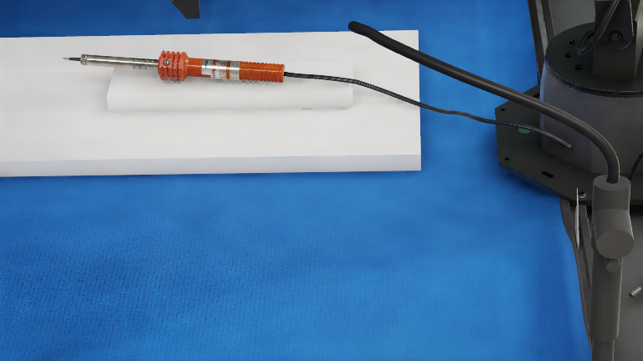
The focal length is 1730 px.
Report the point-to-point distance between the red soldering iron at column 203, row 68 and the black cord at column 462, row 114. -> 0.24m
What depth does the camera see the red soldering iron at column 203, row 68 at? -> 1.54m
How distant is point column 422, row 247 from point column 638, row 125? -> 0.20m
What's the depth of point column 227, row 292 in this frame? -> 1.34m
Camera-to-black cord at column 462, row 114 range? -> 1.47m
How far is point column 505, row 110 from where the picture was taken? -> 1.50m
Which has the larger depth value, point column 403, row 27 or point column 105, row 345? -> point column 403, row 27
